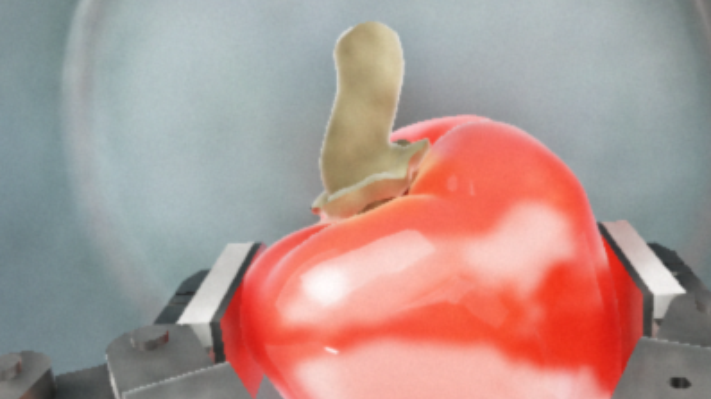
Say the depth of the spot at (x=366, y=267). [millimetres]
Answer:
116 mm.
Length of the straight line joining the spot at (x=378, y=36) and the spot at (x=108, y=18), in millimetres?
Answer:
78 mm.
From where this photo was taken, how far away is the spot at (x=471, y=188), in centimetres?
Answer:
12.0 cm.
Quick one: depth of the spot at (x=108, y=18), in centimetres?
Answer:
17.6 cm.
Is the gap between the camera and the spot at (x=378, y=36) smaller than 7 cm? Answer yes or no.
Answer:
No.
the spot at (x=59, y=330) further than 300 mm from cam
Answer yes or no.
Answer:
No.
